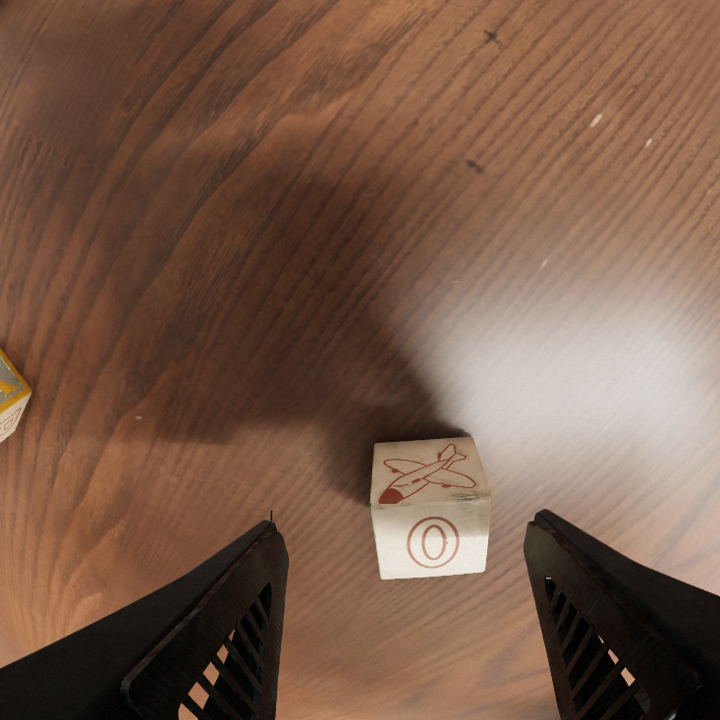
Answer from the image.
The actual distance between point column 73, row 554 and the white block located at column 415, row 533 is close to 184mm.
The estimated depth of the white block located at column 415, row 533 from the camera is 96mm.
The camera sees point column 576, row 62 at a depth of 79mm.
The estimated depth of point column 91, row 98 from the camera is 90mm.
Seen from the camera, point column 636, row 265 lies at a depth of 96mm.
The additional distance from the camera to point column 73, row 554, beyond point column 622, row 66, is 82mm.
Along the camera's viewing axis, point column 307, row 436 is 123mm out.
